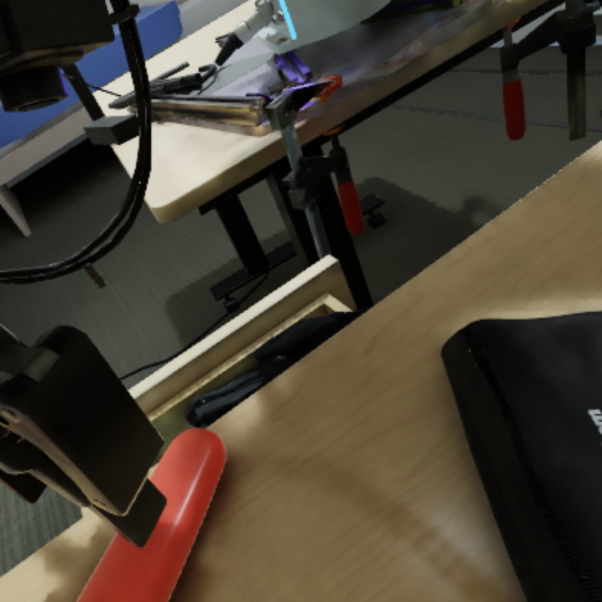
The distance from the camera to the spot at pixel column 268, row 330 is 54.8 centimeters.
The scene depth at the spot at pixel column 512, row 113 is 76.0 centimeters.
The estimated depth of the spot at pixel column 260, row 506 from the camera is 25.3 centimeters.
The direct distance between the spot at pixel column 508, row 193 and the spot at pixel column 239, row 547 works out to 162.9 centimeters.
